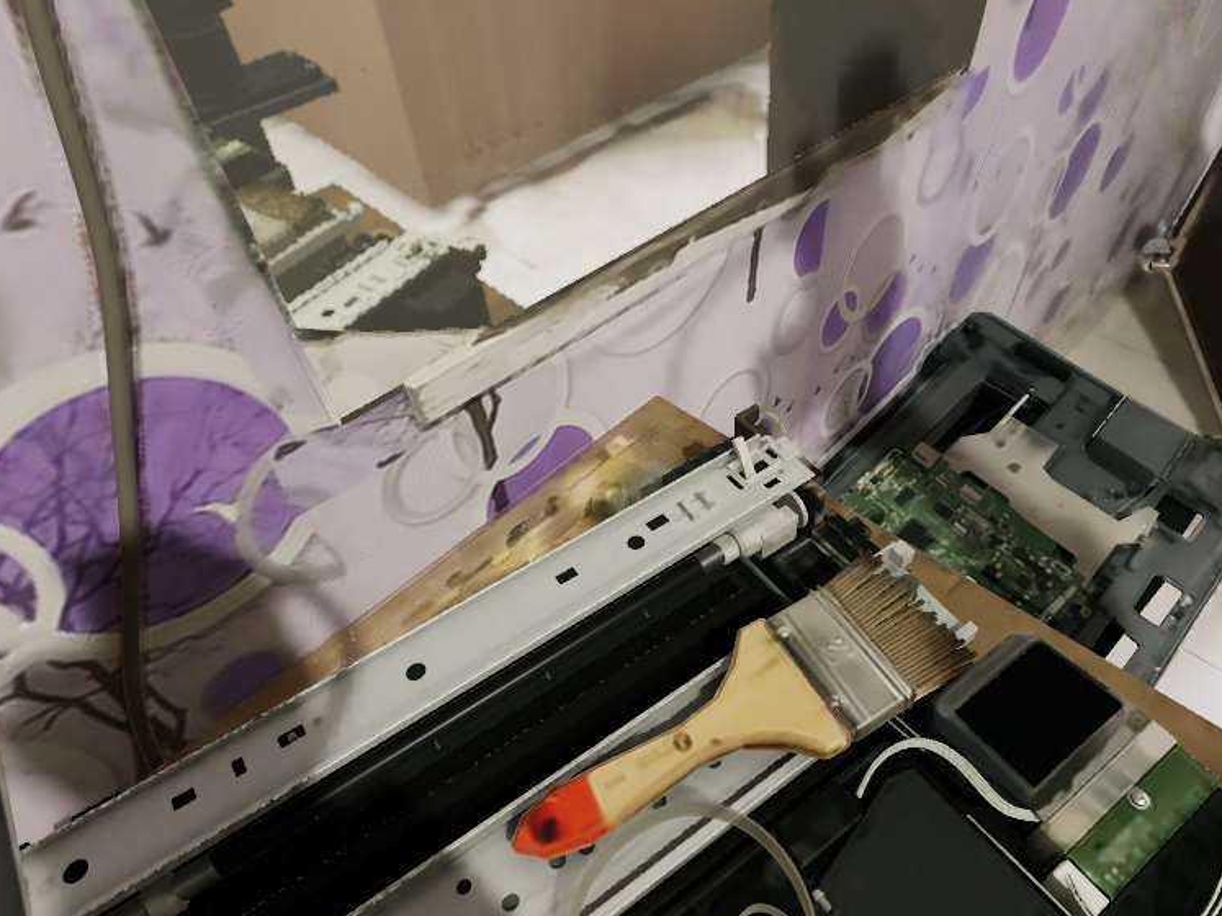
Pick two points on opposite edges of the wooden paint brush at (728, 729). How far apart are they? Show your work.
Real size ≈ 17.9 cm
Edges: (526, 856), (918, 610)
Size in pixels = √((918 - 526)² + (856 - 610)²) = 463 px
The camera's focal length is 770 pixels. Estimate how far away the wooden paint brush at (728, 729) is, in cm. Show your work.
Depth = focal length · real size / size in pixels = 770 · 17.9 / 463 = 29.8 cm
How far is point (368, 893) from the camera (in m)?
0.295
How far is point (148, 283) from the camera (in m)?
0.273
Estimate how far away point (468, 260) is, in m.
0.366
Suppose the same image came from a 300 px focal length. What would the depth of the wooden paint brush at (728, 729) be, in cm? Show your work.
Depth = focal length · real size / size in pixels = 300 · 17.9 / 463 = 11.6 cm
